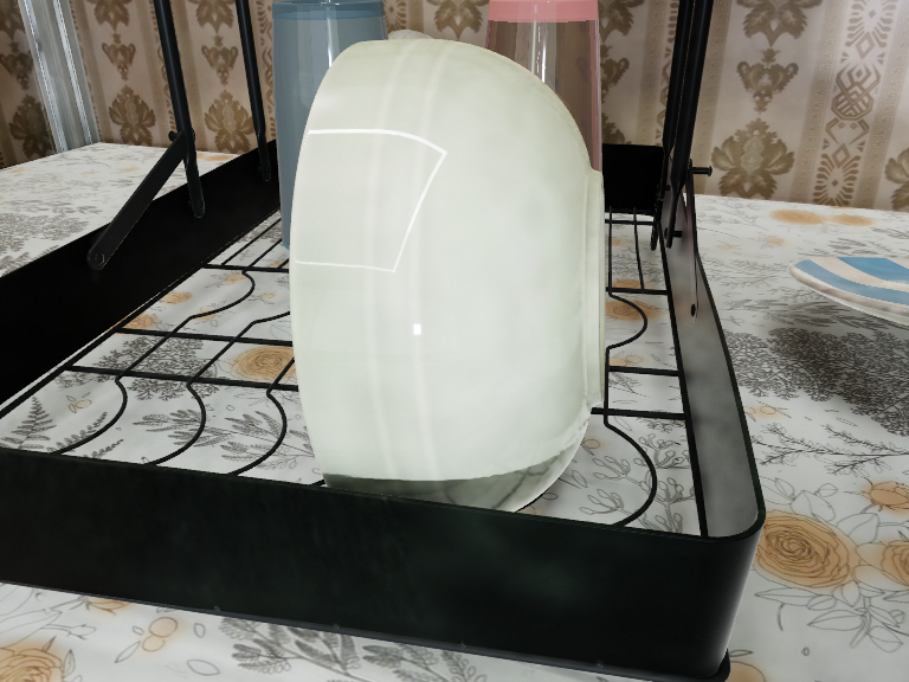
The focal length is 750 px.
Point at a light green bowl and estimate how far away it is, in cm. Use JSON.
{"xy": [488, 163], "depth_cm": 17.7}
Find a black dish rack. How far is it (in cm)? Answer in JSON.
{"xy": [375, 572], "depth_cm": 19.3}
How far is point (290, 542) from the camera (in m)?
0.194
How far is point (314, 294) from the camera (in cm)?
17.2
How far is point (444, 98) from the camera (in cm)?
18.3
